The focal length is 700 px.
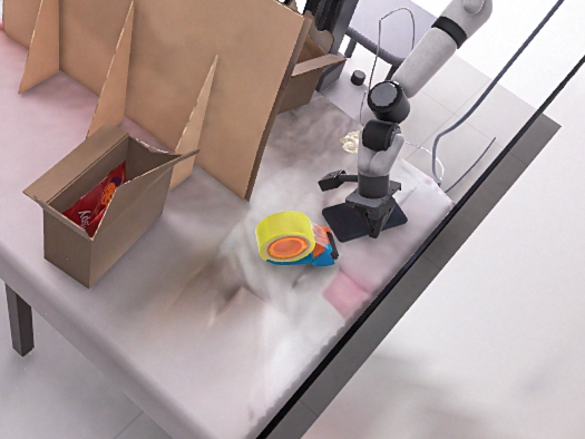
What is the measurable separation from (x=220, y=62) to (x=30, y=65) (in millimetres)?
420

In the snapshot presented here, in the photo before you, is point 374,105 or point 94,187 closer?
point 94,187

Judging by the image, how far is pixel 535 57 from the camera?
2.776 metres

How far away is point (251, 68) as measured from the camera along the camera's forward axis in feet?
3.697

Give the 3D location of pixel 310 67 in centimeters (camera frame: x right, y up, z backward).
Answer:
(3.4, 29.5, -137.5)

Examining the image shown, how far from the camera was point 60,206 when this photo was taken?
3.582ft

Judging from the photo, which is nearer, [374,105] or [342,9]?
[374,105]

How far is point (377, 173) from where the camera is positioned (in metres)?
1.260

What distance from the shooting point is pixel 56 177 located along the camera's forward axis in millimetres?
1082

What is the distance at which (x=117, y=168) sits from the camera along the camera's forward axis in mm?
1170

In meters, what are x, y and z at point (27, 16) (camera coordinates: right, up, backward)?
(-0.524, 0.402, -1.364)

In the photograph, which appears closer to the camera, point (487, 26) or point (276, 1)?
point (276, 1)

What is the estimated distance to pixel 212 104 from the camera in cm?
122.0

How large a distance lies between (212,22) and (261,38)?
0.295ft

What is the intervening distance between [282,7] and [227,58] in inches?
6.03

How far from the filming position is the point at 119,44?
1196mm

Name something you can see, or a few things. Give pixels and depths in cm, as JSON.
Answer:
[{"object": "open cardboard box", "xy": [108, 144], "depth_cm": 114.6}, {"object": "grey cable", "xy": [533, 33], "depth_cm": 90.3}]

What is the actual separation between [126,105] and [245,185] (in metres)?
0.292
